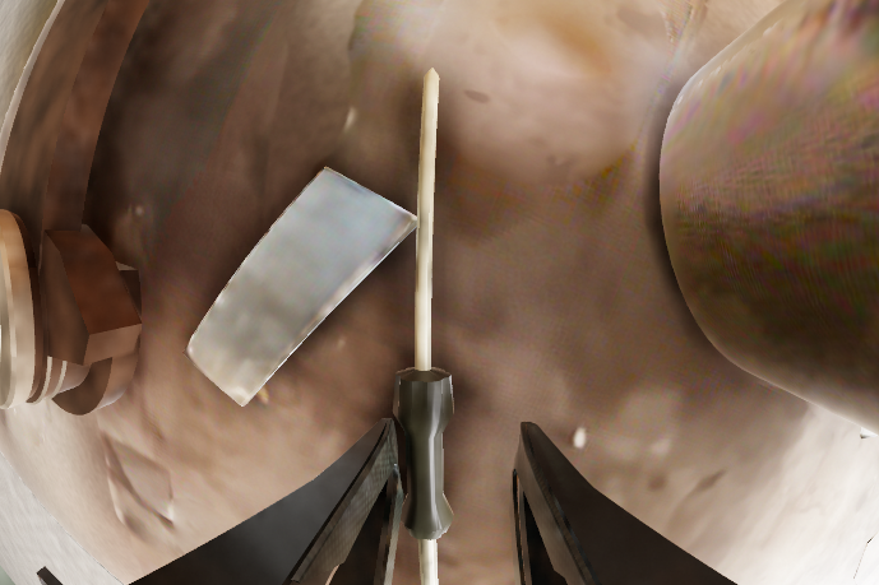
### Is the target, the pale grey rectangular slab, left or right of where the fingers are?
left

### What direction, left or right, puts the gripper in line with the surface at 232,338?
left

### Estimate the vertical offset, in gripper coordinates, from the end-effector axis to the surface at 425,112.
79 mm up

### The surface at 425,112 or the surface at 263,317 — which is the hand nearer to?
the surface at 263,317

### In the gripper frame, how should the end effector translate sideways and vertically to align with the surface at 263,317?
53 mm left, 28 mm up

